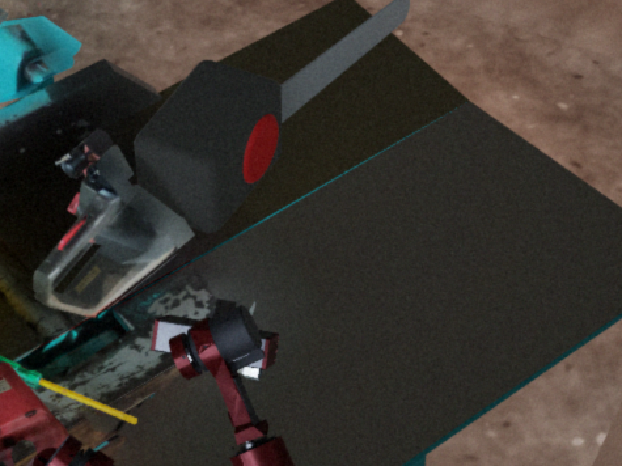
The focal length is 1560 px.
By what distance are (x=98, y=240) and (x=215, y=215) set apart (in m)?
0.205

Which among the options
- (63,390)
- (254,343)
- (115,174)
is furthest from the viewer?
(115,174)

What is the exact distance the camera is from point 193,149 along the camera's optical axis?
2357mm

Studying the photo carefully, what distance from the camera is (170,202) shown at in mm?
2426

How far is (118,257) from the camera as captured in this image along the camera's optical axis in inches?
93.50

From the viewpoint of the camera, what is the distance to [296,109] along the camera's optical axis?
2.598m

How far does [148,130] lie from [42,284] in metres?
0.312

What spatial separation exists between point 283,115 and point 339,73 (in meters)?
0.152

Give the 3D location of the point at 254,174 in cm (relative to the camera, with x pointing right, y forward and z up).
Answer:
(-8.9, 247.6, 9.3)

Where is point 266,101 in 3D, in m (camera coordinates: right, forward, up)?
(-0.070, 2.453, 0.207)

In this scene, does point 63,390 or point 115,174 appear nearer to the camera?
point 63,390

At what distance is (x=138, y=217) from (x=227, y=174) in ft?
0.502

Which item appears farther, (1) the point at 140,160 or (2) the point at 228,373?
(1) the point at 140,160

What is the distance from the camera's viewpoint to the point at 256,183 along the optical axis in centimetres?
250.7

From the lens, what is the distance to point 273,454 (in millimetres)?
1909

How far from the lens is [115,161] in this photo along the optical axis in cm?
235.7

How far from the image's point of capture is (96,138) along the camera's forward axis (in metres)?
2.421

